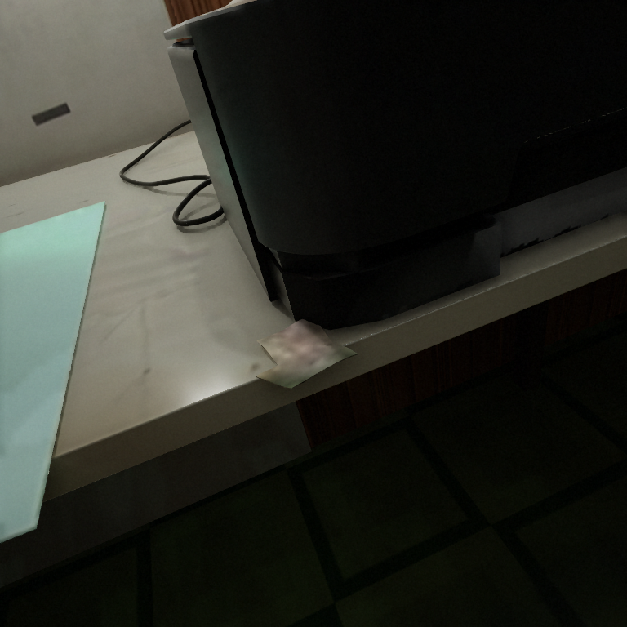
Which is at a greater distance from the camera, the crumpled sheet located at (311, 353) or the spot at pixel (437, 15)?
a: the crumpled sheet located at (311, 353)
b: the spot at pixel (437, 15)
a
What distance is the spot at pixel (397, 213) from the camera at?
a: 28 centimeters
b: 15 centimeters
b
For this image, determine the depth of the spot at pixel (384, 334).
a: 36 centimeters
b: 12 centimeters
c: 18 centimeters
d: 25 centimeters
c
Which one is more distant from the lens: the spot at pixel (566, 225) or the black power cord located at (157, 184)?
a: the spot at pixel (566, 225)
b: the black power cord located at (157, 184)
b
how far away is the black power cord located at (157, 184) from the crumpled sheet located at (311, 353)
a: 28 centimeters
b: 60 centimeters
a
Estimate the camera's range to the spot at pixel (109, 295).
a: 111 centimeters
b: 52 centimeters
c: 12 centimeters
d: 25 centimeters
d
